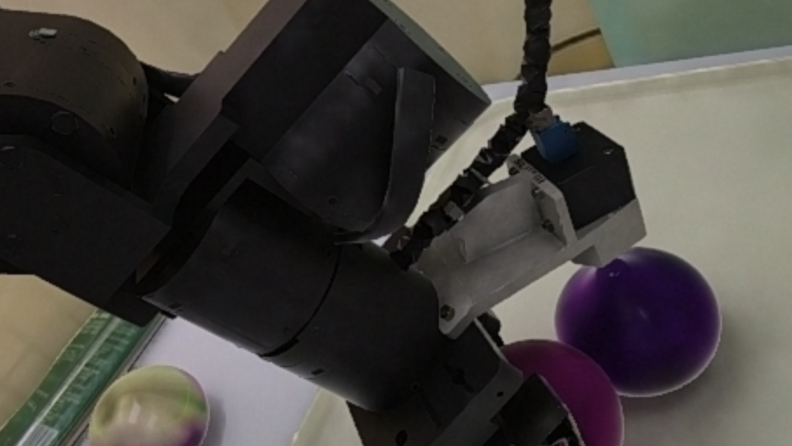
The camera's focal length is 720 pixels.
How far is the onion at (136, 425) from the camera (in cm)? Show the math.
True size ≈ 7.7 cm
Opposite edges: (89, 425), (207, 425)
Size in pixels = 207 − 89 = 118 px
Depth = focal length × true size ÷ size in pixels = 720 × 7.7 ÷ 118 = 47.0 cm
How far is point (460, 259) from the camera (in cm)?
28.2
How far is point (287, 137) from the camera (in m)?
0.215
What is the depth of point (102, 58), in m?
0.224
